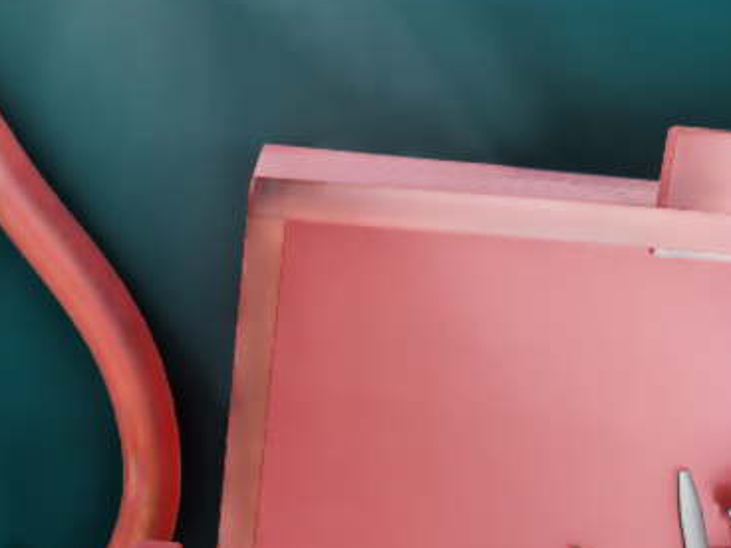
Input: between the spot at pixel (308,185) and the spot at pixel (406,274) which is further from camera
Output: spot at pixel (406,274)
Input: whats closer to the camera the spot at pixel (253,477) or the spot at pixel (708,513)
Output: spot at pixel (253,477)
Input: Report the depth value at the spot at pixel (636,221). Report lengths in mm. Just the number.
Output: 111
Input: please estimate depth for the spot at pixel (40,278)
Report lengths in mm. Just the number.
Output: 174
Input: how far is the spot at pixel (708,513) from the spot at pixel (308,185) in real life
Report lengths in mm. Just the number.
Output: 98
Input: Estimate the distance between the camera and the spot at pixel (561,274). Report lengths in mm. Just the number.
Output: 174
